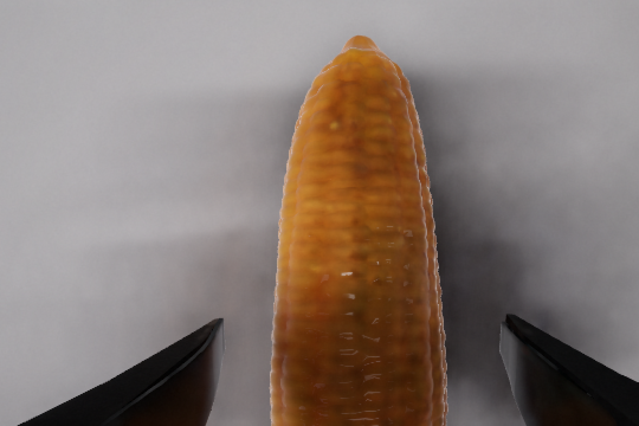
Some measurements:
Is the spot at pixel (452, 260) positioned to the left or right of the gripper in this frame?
Right.

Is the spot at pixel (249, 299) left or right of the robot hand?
Left.

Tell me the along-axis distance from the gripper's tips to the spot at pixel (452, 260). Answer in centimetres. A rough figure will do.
~3 centimetres.

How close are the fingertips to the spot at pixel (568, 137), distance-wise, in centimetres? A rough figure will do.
~10 centimetres.

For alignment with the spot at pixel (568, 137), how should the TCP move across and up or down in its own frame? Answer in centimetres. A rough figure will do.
Right: 7 centimetres, then up: 5 centimetres.

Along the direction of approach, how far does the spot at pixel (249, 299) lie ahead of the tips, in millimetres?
~30 millimetres.

